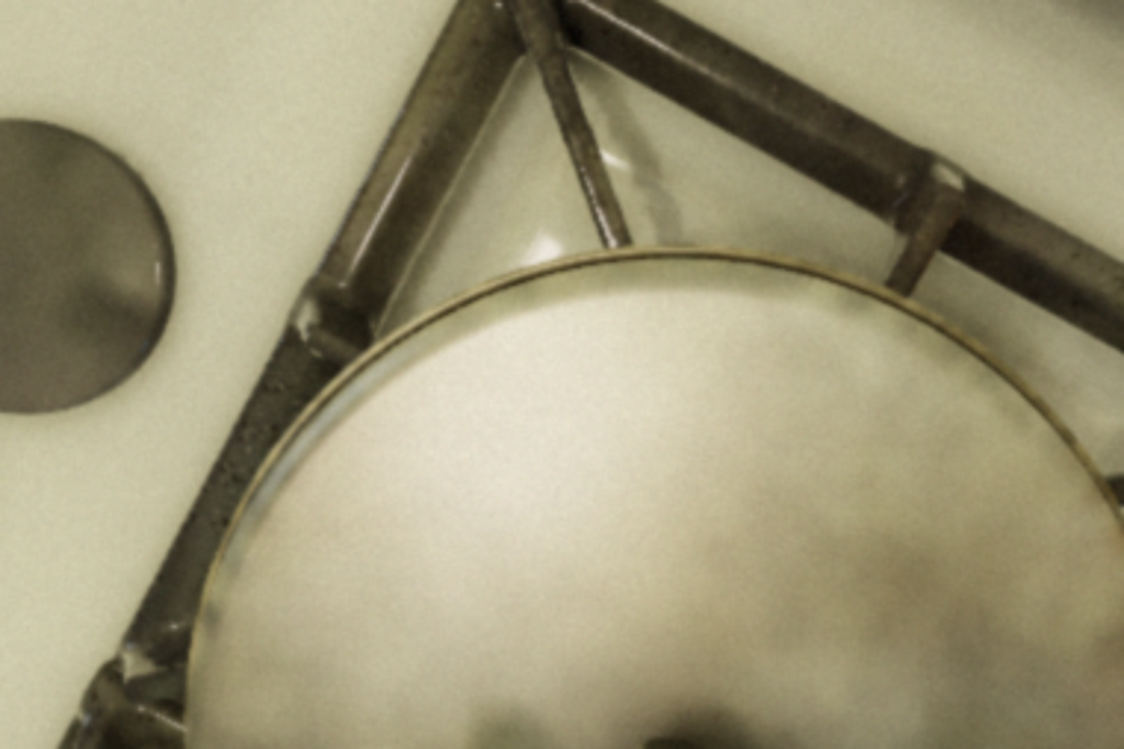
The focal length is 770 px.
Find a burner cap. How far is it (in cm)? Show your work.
Position in the image: (13, 299)
Opposite edges: (23, 117), (23, 415)
Size in the image = 415 - 117 = 298 px
Actual size: about 7.9 cm
Depth = focal length * actual size / size in the image = 770 * 7.9 / 298 = 20.4 cm
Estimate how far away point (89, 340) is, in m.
0.206
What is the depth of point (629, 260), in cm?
12.2
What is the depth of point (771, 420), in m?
0.115
